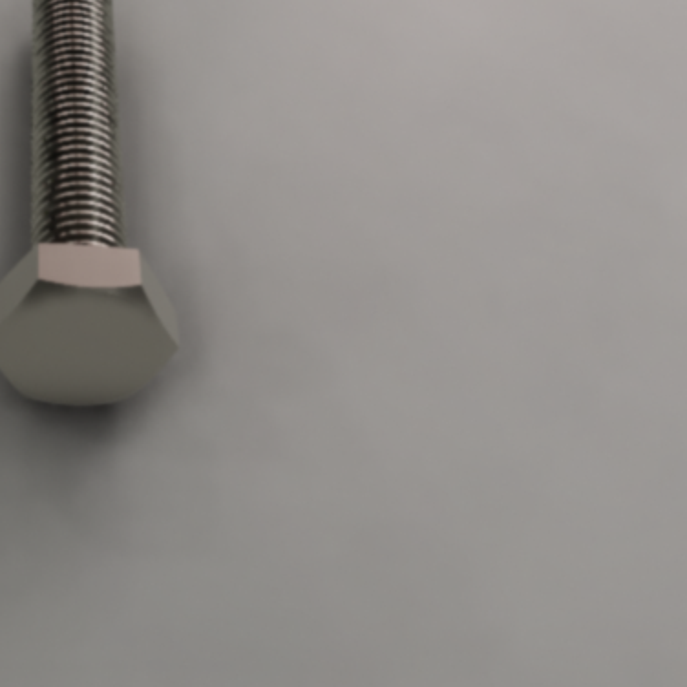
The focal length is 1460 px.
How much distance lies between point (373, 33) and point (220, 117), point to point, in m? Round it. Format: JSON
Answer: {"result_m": 0.03}
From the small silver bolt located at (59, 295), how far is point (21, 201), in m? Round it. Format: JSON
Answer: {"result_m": 0.03}
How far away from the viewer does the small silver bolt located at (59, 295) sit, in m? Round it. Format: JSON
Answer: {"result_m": 0.13}
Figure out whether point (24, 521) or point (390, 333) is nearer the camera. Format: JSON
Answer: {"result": "point (24, 521)"}
